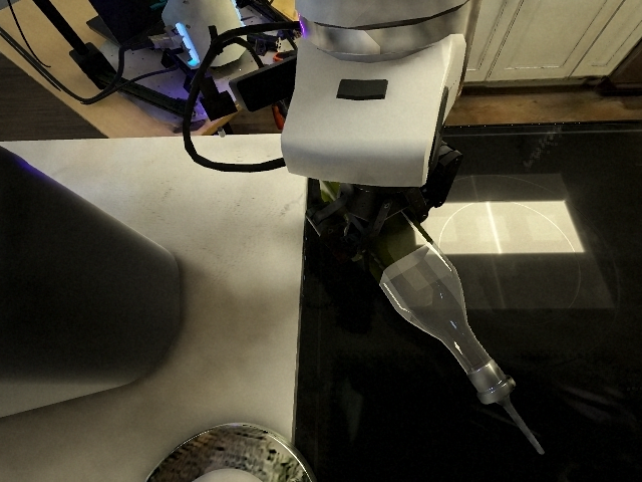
The olive oil bottle @ (440, 301) or the surface at (162, 250): which one is farther away from the camera? Reply in plain English.
That's the surface at (162, 250).
What's the depth of the surface at (96, 64) in this frame? Reply in plain English.
About 738 mm from the camera.
Work out how far the surface at (362, 256) is from the camera's viewpoint. Reply in plain English.
283 mm, roughly.
Which of the surface at (527, 38) or the surface at (446, 244) is the shorter distance from the camera? Reply in plain English.
Looks like the surface at (446, 244).
From the olive oil bottle @ (440, 301), how far is the surface at (575, 440)? Reply in plain English.
About 174 mm.
Tell me the distance between the camera and the surface at (575, 440). Reply in plain English.
Maybe 244 mm.
What depth would a depth sensor at the camera report for the surface at (535, 45)? Reply in plain English.
I'd estimate 1367 mm.
Length of the straight line joining the surface at (527, 38) and the surface at (162, 250)? Reply in plain English.
About 1819 mm, straight-line.
